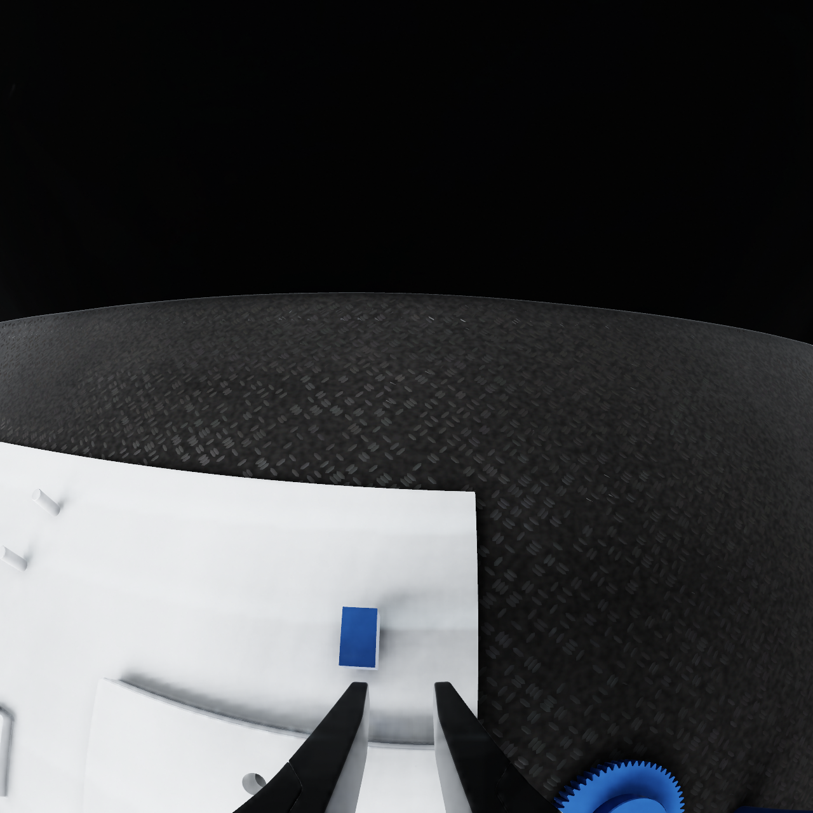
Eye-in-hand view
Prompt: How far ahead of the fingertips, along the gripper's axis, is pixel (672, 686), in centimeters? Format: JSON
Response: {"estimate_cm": 3}

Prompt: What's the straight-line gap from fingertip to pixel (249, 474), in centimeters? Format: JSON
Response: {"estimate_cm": 14}

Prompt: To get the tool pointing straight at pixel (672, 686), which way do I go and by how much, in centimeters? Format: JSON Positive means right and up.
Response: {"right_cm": 12, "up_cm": -5}

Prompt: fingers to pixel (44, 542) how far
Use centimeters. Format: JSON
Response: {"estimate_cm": 21}

